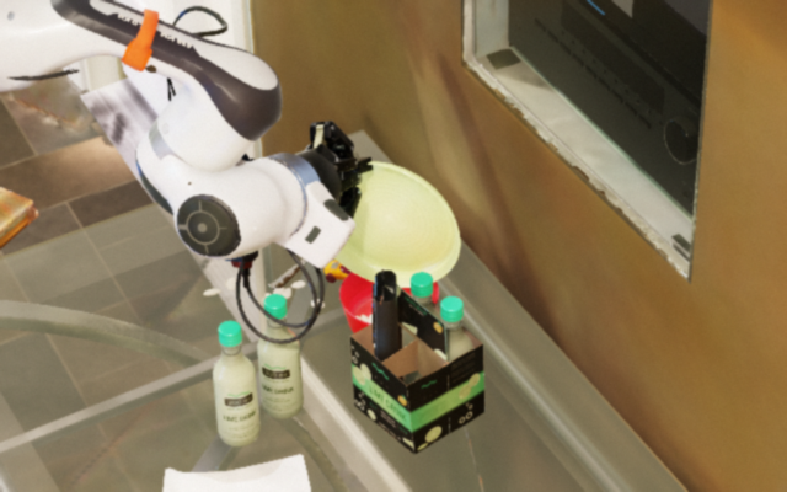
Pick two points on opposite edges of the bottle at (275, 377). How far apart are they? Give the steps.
True span ≈ 4.9 cm
Opposite edges: (259, 379), (302, 376)
Span in the image = √((302 - 259)² + (379 - 376)²) = 43 px
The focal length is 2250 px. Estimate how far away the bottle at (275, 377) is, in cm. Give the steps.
Distance = focal length × true span / span in the image = 2250 × 4.9 / 43 = 256.4 cm
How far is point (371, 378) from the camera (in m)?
2.558
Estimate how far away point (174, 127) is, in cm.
232.7
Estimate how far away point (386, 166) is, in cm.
258.8
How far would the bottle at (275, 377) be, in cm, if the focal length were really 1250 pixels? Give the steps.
Distance = focal length × true span / span in the image = 1250 × 4.9 / 43 = 142.4 cm
